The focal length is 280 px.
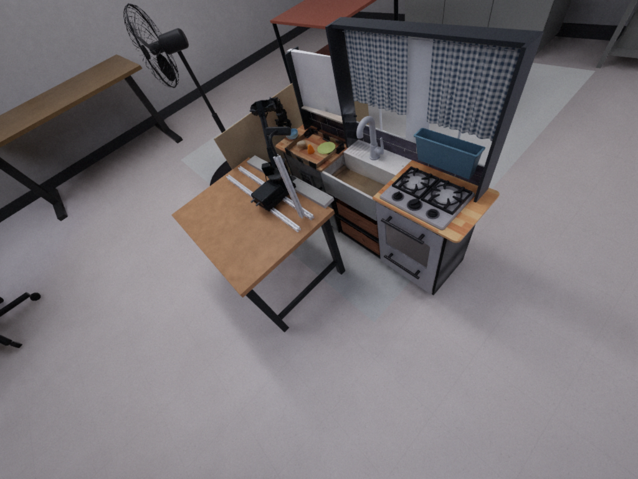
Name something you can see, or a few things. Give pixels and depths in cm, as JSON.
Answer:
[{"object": "oven door", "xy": [397, 244], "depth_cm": 131.4}, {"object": "tap spout", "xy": [369, 118], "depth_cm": 114.6}, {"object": "cardboard fence", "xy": [287, 151], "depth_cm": 149.6}]

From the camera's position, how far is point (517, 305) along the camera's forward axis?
1.301 m

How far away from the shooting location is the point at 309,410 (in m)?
1.247

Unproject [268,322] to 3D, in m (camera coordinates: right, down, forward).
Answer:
(-0.281, 0.460, 1.537)

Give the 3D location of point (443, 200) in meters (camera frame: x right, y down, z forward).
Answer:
(0.477, -0.150, 1.067)

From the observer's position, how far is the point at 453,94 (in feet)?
2.983

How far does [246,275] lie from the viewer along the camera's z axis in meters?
1.105

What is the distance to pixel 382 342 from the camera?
4.401ft

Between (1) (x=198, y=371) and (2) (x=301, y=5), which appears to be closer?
(1) (x=198, y=371)

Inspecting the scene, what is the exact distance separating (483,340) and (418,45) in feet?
3.969

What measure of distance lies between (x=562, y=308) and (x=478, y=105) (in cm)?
101.5

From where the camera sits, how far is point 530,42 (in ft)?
2.117

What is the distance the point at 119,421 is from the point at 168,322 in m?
0.512

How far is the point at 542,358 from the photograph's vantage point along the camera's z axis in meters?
1.160

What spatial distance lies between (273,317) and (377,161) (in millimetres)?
891

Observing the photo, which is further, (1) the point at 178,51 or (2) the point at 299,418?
(1) the point at 178,51

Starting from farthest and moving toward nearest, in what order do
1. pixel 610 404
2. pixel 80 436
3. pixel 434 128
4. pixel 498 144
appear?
pixel 434 128 > pixel 80 436 > pixel 610 404 > pixel 498 144

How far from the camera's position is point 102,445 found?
1363 millimetres
